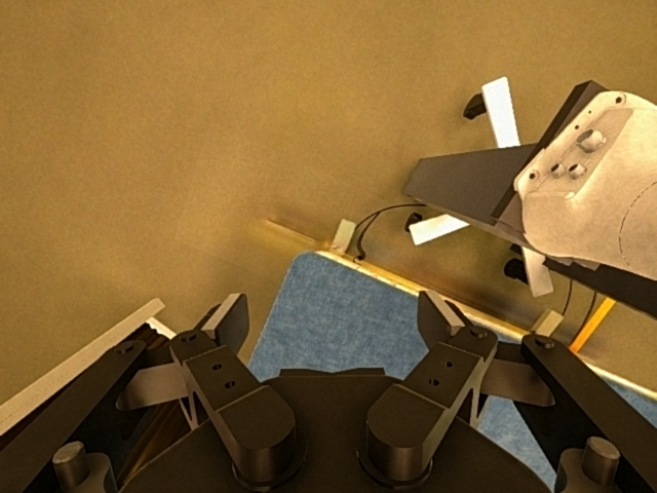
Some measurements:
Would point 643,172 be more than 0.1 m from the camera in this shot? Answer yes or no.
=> yes
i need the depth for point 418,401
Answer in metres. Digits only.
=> 0.063
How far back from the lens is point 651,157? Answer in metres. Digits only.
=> 0.308
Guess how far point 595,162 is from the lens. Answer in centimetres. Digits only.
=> 34.0
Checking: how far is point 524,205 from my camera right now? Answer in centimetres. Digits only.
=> 41.7
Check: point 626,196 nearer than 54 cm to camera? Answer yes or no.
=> yes
